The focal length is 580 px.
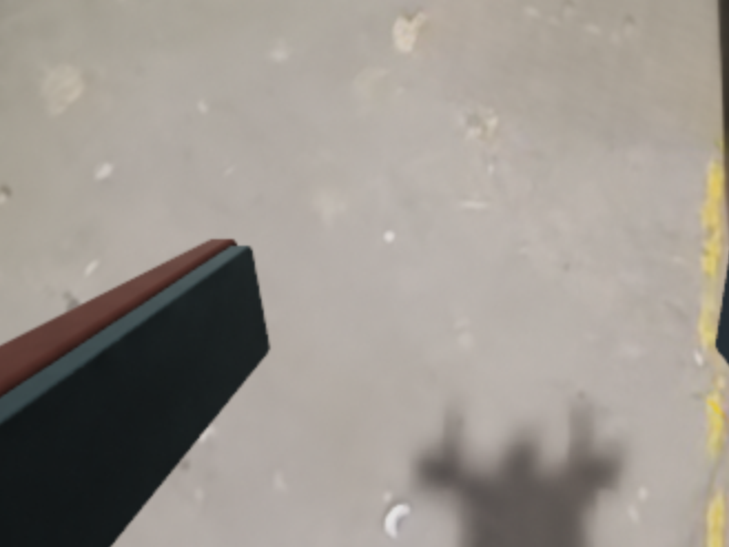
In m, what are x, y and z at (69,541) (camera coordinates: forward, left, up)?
(0.060, 0.026, -0.026)

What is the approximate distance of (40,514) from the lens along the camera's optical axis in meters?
0.06

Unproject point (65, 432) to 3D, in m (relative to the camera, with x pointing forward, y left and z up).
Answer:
(0.061, 0.026, -0.016)

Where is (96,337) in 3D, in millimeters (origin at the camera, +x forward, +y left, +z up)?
(70, 27, -8)

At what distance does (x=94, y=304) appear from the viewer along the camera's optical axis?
7.8 cm

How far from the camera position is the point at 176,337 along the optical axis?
80mm

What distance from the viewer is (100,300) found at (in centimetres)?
7.9

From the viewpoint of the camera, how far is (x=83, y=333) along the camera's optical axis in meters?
0.07

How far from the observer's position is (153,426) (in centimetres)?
7.4

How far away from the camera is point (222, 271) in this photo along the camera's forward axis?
0.304 feet

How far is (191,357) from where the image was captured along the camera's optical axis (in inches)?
3.27

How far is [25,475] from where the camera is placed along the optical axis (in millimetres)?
56
